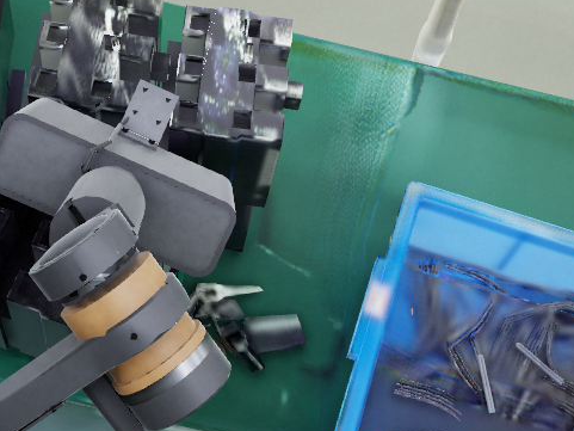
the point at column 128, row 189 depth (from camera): 63.0cm
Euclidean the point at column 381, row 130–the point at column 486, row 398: 28.3cm
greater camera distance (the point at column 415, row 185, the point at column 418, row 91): The point at column 418, row 91
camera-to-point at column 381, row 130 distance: 116.3cm
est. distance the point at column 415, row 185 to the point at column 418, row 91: 18.6cm
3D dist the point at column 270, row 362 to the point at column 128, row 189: 45.8cm
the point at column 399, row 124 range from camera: 116.8cm
